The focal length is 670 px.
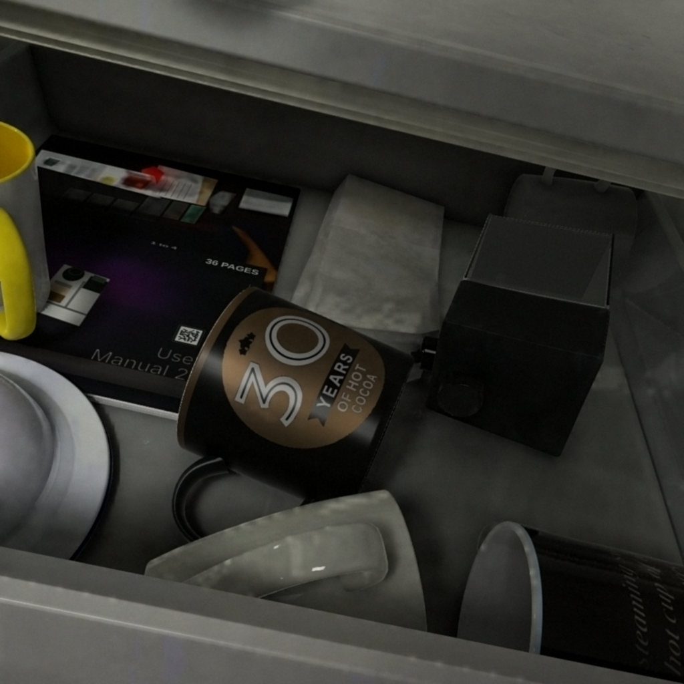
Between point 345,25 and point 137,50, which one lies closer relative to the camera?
point 345,25

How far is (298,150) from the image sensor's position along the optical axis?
0.571 m

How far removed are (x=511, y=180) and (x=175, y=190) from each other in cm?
28.0

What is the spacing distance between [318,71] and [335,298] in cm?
14.5

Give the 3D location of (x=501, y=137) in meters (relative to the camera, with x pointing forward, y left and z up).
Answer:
(0.370, -0.088, 0.113)

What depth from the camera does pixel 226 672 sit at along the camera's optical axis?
166mm

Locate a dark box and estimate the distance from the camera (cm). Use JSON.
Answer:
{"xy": [576, 258], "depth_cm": 42.7}

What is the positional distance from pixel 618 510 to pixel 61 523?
30.0 centimetres

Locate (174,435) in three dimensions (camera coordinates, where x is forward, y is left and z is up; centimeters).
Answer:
(36.6, 9.1, -5.1)

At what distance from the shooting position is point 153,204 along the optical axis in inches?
20.52

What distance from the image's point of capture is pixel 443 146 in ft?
1.822

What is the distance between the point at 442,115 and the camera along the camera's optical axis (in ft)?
1.200

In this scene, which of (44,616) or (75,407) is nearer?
(44,616)

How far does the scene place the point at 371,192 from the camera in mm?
566

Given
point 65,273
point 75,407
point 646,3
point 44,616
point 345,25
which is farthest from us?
point 646,3

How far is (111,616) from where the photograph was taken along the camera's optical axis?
156 mm

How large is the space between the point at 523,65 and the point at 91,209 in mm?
327

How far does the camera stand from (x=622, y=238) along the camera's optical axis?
504 millimetres
